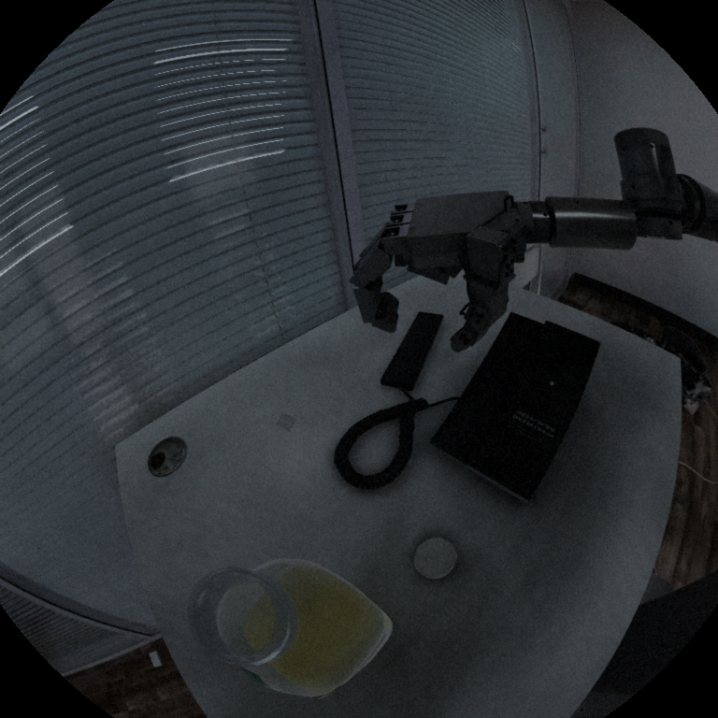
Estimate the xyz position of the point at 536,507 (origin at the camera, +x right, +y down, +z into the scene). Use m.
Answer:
(0.172, 0.144, 0.231)

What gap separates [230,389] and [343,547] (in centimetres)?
29.7

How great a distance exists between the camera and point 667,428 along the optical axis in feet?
0.800

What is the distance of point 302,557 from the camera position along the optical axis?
0.229 m

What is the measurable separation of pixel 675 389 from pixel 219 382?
75.4cm

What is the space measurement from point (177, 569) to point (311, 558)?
14.8cm

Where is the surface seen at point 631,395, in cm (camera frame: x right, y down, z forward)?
(39.4, 5.3, 30.4)

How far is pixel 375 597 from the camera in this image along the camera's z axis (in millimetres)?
194

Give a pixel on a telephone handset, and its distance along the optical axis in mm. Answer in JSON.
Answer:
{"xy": [414, 352], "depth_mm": 432}

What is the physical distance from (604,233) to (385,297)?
0.258m

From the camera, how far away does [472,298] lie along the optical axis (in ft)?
0.773

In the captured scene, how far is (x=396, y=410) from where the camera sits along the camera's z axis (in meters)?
0.343

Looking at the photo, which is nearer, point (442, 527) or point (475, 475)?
point (442, 527)

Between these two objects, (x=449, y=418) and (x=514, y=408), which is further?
(x=449, y=418)

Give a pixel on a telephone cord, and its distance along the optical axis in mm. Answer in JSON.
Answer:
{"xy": [366, 424], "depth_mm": 333}

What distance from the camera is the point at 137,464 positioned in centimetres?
32.4

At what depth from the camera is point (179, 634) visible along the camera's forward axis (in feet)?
0.514

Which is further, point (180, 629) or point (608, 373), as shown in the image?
point (608, 373)

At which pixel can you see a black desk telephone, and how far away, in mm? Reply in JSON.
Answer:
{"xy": [527, 395], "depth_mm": 268}

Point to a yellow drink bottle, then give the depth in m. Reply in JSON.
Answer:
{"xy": [293, 600], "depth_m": 0.065}

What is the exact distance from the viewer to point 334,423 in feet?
1.171
